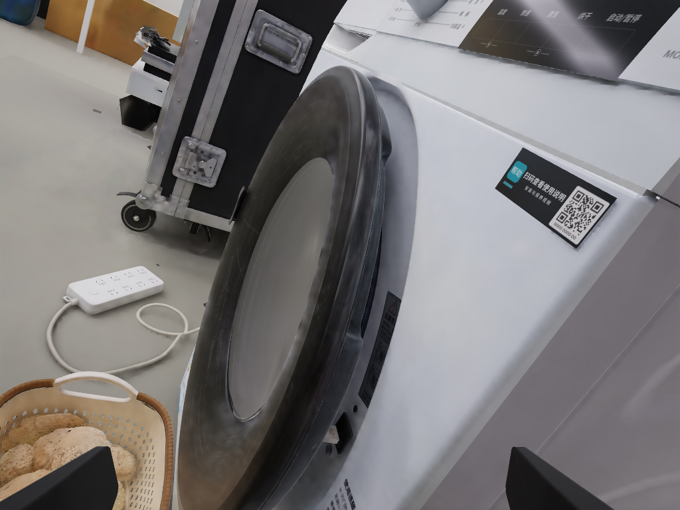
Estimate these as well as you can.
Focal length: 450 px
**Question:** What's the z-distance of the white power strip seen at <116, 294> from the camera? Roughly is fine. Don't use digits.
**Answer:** Forty-two inches

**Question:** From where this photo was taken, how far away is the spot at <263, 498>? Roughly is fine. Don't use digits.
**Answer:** Twelve inches

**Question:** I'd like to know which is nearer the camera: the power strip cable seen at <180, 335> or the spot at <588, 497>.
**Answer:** The spot at <588, 497>

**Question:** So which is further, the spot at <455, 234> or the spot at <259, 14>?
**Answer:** The spot at <259, 14>

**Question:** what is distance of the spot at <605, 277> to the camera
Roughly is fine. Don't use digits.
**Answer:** Seven inches

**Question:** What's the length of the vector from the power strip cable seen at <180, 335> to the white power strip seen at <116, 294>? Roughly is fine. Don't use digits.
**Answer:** Seven inches

